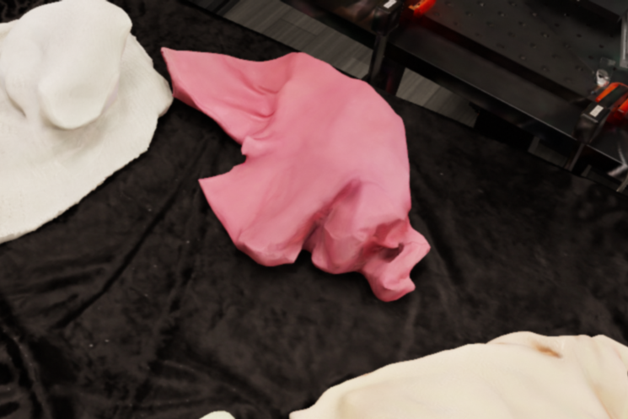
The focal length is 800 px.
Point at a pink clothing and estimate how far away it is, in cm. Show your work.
Position in the image: (283, 118)
Edge pixels: (204, 193), (406, 140)
Apparent size = √((406 − 204)² + (193 − 140)²) = 209 px
Physical size ≈ 17.0 cm
Depth = focal length × physical size / apparent size = 800 × 17.0 / 209 = 65.1 cm
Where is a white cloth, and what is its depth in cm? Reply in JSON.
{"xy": [33, 103], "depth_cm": 62.0}
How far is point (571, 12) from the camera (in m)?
0.856
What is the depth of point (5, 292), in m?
0.580
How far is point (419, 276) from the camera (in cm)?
62.8
